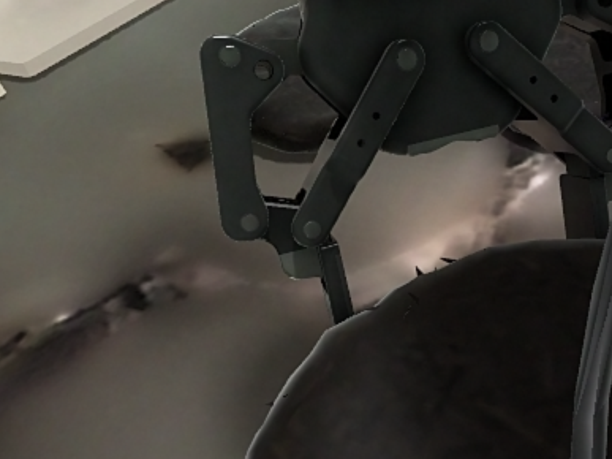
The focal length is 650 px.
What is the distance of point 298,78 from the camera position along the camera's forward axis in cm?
55.0

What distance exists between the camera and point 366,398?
17.3cm

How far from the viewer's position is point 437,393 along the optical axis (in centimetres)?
17.0

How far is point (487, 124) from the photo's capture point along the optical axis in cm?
20.5

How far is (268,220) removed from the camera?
0.201 metres

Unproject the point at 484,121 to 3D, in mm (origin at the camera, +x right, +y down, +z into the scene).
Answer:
(57, -33, 204)

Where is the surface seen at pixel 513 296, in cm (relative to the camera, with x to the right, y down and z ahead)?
(6.3, 2.1, 18.9)

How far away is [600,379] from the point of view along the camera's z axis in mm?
102

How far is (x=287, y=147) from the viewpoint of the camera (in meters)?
0.531

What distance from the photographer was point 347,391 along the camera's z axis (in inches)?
6.95

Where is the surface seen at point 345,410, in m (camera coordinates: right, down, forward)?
(0.012, 0.050, 0.172)

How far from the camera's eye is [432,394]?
0.559 feet
